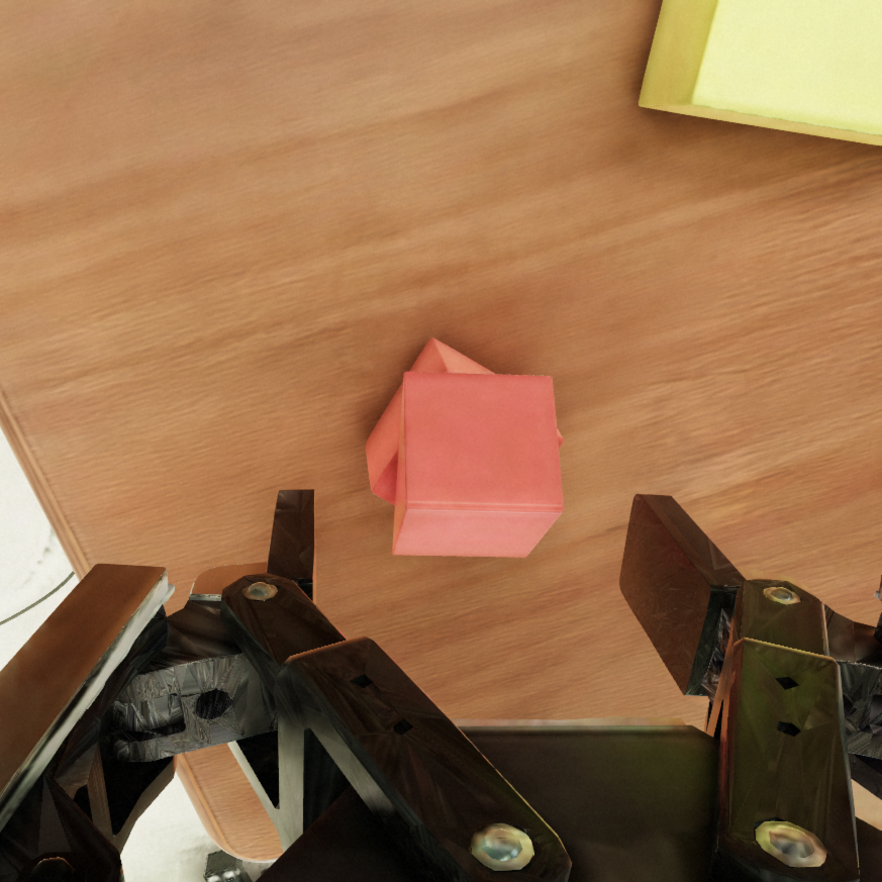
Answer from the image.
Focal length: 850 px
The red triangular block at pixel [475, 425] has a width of 30 millimeters.
